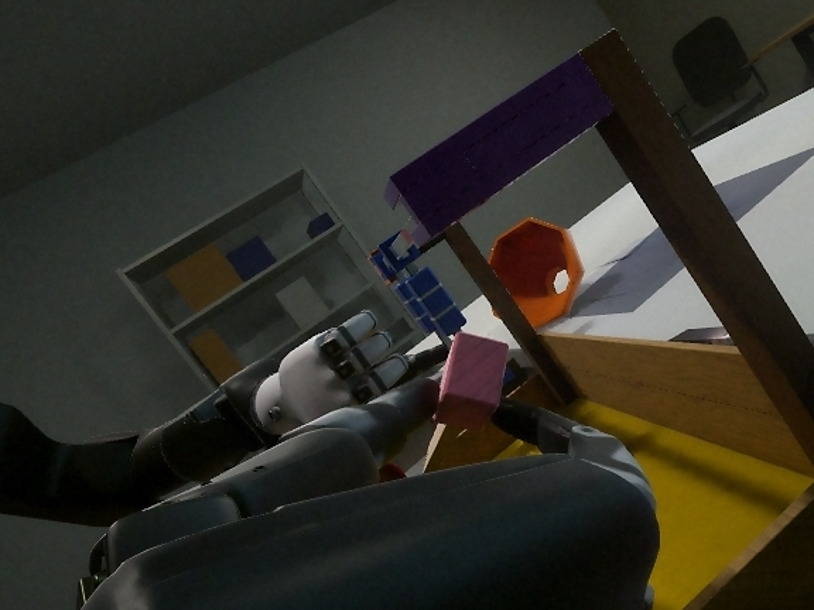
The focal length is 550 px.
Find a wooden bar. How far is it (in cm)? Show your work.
Position in the image: (461, 396)
Edges: (438, 401), (492, 414)
Span in the image = √((492 - 438)² + (414 - 401)²) = 56 px
True span ≈ 1.7 cm
Distance = focal length × true span / span in the image = 550 × 1.7 / 56 = 16.7 cm
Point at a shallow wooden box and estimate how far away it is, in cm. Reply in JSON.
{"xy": [796, 494], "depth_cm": 24.4}
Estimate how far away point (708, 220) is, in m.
0.187
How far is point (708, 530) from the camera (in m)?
0.258
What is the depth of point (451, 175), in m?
0.167
